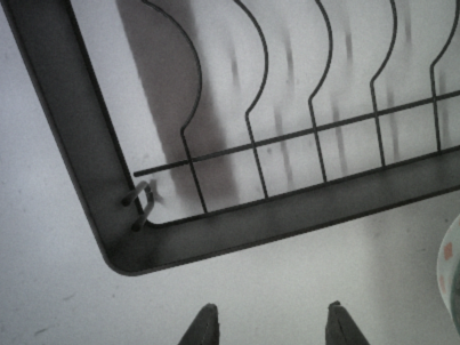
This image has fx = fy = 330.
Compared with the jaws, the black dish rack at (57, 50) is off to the left.
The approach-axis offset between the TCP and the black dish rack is 78 mm.
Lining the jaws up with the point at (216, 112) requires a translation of 32 mm to the left and 22 mm up.
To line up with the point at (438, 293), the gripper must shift right.
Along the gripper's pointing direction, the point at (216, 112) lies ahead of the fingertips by 127 mm.
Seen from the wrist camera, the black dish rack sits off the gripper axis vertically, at 64 mm up.
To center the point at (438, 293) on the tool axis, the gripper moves 127 mm to the right and 114 mm down.
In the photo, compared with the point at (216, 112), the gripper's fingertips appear lower.
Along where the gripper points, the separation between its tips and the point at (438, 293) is 105 mm.
